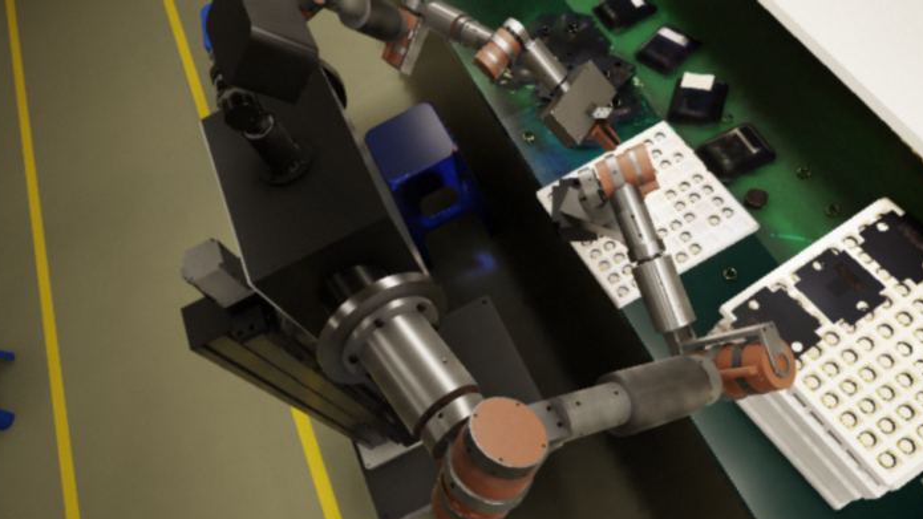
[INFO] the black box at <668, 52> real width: 0.121 m
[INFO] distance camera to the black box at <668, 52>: 1.469 m
